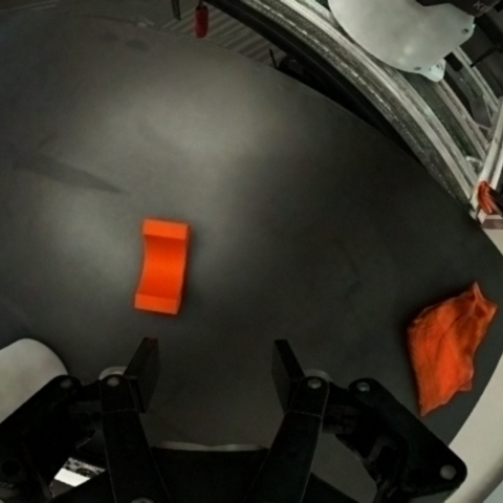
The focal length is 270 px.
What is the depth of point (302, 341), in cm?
21.5
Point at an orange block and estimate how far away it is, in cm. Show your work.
Position in the image: (158, 236)
Edges: (155, 311), (167, 221)
Size in pixels = √((167 - 155)² + (311 - 221)²) = 91 px
Physical size ≈ 6.0 cm
Distance from the camera = focal length × physical size / size in pixels = 270 × 6.0 / 91 = 17.8 cm
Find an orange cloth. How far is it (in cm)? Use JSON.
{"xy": [465, 324], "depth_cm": 21.2}
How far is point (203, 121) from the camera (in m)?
0.197
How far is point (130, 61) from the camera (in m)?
0.188
